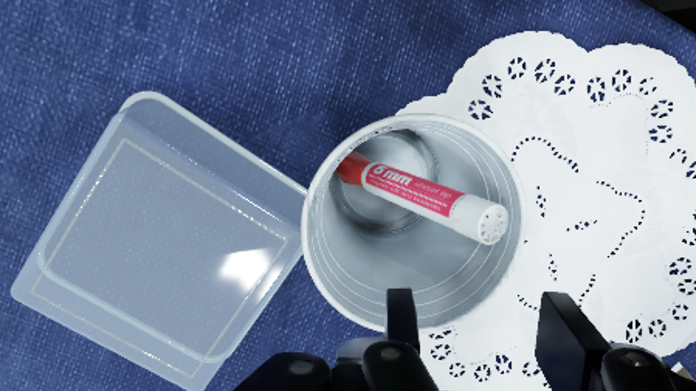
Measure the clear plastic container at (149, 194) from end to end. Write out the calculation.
Real span ≈ 13.4 cm
Edges: (107, 349), (234, 141)
Apparent span = √((234 − 107)² + (349 − 141)²) = 244 px
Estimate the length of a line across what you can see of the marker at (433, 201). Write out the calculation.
Real span ≈ 1.7 cm
Edges: (427, 217), (441, 184)
Apparent span = √((441 − 427)² + (217 − 184)²) = 36 px
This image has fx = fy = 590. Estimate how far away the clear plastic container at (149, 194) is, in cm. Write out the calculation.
Distance = focal length × real span / apparent span = 590 × 13.4 / 244 = 32.4 cm
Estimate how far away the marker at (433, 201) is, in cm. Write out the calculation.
Distance = focal length × real span / apparent span = 590 × 1.7 / 36 = 27.9 cm
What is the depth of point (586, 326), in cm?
14.5
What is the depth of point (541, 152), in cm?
36.5
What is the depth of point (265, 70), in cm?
34.0
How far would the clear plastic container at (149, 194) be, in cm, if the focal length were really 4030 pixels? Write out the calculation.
Distance = focal length × real span / apparent span = 4030 × 13.4 / 244 = 221.3 cm
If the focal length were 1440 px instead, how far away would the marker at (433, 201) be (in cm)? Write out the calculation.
Distance = focal length × real span / apparent span = 1440 × 1.7 / 36 = 68.0 cm
